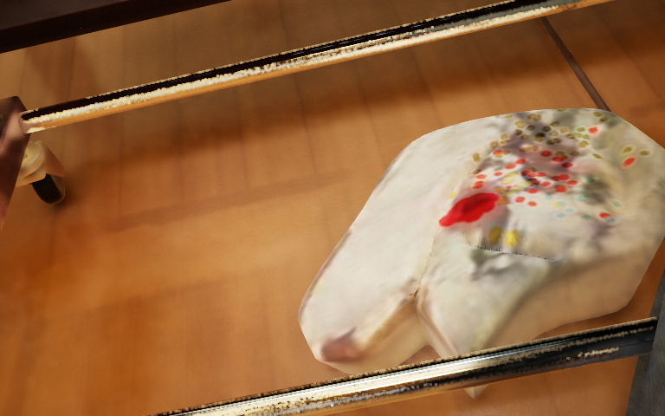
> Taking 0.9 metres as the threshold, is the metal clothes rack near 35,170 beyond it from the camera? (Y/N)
N
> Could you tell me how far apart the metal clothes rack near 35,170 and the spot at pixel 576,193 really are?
About 0.409 metres
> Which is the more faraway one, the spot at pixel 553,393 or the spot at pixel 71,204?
The spot at pixel 71,204
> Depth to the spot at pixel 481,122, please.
About 0.574 metres
